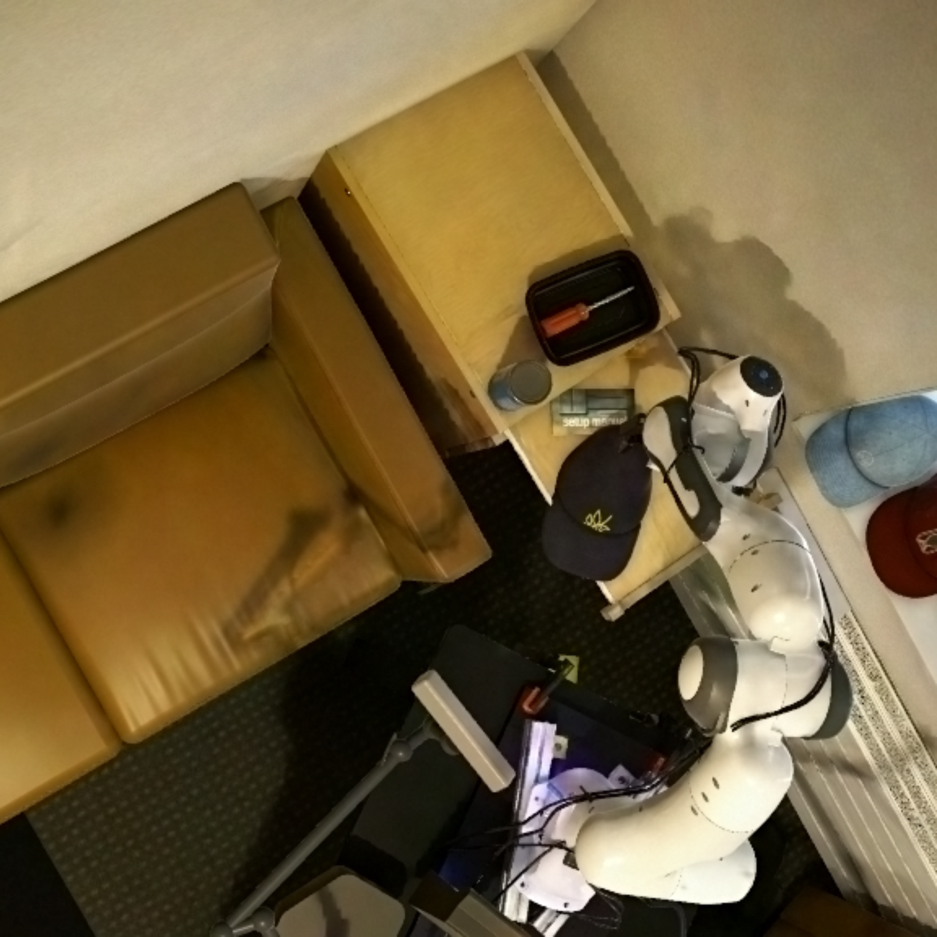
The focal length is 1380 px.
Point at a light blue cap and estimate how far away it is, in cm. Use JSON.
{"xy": [859, 435], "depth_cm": 235.8}
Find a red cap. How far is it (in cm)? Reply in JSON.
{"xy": [926, 542], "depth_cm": 236.8}
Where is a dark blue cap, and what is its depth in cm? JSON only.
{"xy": [607, 505], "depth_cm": 234.0}
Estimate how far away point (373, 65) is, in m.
1.868
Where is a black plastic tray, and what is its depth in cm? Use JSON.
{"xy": [557, 296], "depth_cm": 234.7}
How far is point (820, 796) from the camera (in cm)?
284.8
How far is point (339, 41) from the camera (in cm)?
164.9
